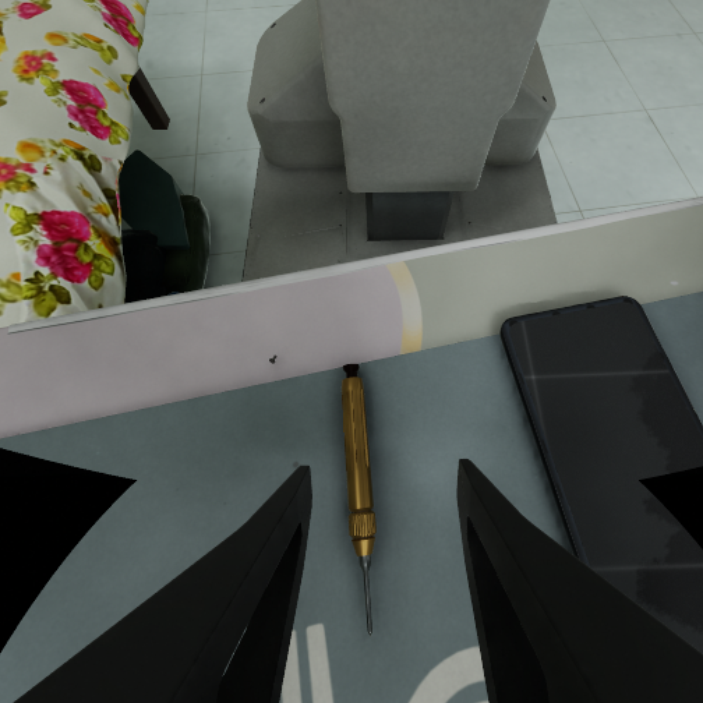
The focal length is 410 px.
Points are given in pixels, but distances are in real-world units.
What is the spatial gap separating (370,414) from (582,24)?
1.56 meters

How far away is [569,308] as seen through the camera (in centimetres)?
19.7

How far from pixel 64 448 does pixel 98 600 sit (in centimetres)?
6.4

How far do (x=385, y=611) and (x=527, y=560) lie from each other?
0.400 ft

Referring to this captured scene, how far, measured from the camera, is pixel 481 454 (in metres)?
0.19

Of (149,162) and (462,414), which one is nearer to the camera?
(462,414)

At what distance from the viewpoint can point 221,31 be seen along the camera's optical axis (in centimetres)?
114.9

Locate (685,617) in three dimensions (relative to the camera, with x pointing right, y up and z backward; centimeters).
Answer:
(12.7, -9.7, -16.1)

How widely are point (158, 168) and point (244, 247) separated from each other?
9.74 inches

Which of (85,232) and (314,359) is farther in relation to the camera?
(85,232)

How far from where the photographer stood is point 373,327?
0.702ft

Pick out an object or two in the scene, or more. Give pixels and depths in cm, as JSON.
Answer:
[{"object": "gold precision screwdriver", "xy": [361, 500], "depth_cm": 17.9}]

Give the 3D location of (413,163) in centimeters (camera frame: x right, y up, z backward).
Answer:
(7.3, 21.8, -43.4)

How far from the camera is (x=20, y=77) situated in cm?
53.0

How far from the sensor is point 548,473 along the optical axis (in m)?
0.18

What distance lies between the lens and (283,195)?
2.155 feet

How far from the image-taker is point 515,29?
0.926 feet

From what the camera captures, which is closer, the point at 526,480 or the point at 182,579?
the point at 182,579
